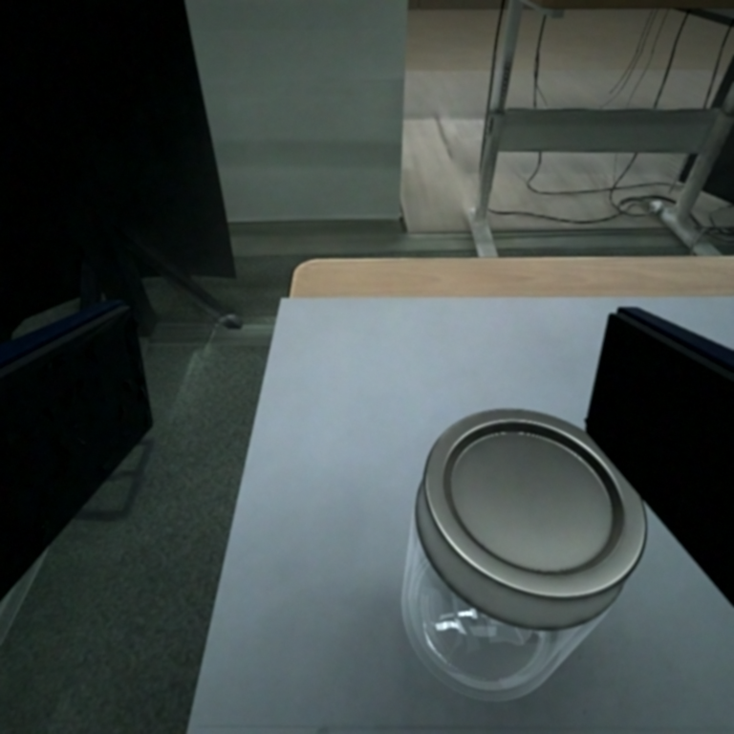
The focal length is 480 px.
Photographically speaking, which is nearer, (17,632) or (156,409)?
(17,632)

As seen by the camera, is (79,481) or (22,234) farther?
(22,234)

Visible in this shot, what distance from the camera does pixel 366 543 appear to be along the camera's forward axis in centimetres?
25.4

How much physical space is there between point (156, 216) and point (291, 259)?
0.518 m

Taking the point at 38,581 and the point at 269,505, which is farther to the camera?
the point at 38,581

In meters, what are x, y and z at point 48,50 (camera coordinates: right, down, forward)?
(-0.572, -0.569, 0.853)

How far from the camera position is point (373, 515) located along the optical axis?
10.46 inches

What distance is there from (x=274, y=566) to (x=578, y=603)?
0.523 feet

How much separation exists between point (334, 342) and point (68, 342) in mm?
305

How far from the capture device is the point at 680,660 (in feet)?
0.701

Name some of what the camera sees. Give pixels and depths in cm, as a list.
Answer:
- silver metal lid (507,536): 14.7 cm

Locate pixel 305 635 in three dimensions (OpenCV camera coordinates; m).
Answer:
(-0.029, 0.125, 0.222)

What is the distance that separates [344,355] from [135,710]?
2.267 feet

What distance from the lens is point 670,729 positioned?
0.642ft

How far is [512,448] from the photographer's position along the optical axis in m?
0.172

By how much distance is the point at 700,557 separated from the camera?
2.46 inches

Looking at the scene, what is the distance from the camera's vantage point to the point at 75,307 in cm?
141.3

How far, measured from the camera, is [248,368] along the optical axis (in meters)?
1.220
